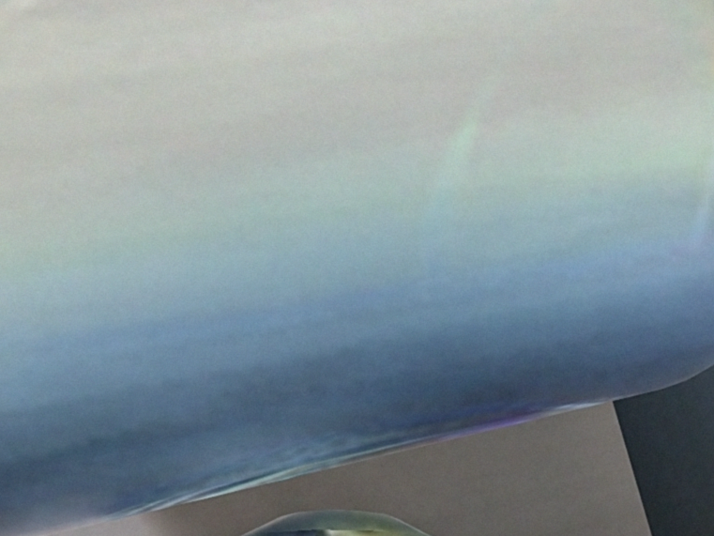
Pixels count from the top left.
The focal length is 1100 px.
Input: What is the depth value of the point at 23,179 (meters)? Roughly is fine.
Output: The point at 23,179 sits about 0.09 m away.
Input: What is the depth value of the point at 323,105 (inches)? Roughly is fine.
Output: Looks like 4 in.
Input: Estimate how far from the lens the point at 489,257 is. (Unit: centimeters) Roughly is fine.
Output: Roughly 11 cm from the viewpoint.
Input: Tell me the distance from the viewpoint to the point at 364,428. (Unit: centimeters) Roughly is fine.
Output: Approximately 11 cm.
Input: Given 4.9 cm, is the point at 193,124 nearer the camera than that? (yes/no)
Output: no
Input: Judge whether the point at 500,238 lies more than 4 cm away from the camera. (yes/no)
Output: yes
